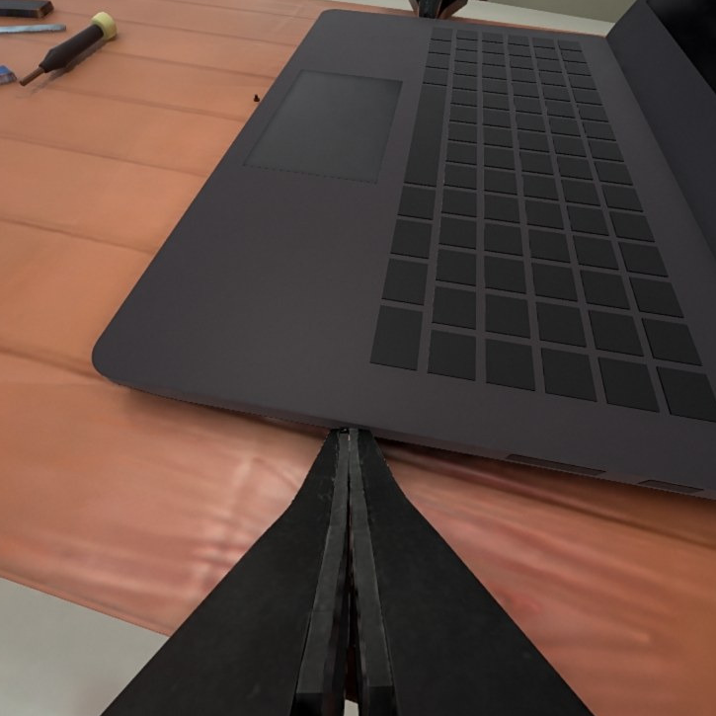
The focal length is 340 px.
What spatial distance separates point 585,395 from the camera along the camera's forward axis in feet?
0.321

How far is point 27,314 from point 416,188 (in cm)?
16.1

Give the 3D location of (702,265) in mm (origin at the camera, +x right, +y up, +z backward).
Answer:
(127, 34, -128)

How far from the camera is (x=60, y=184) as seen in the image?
17.1 cm

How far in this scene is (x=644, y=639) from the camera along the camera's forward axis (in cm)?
8.5

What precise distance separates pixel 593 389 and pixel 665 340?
3.4 centimetres

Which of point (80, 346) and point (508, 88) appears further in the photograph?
point (508, 88)

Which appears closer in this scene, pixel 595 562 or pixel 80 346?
pixel 595 562

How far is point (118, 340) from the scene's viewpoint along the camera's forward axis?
103mm

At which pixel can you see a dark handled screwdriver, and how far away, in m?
(50, 62), 0.224 m

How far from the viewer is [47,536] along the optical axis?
0.092 metres

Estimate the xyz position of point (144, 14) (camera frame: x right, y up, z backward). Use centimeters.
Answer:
(-18.1, 29.1, -29.3)

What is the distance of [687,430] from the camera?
94mm

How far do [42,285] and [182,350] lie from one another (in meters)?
0.086

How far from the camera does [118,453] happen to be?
10.4 cm

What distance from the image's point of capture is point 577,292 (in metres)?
0.119

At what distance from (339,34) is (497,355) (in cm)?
25.7

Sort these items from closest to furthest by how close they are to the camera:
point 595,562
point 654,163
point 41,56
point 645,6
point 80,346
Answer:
point 595,562, point 80,346, point 654,163, point 645,6, point 41,56
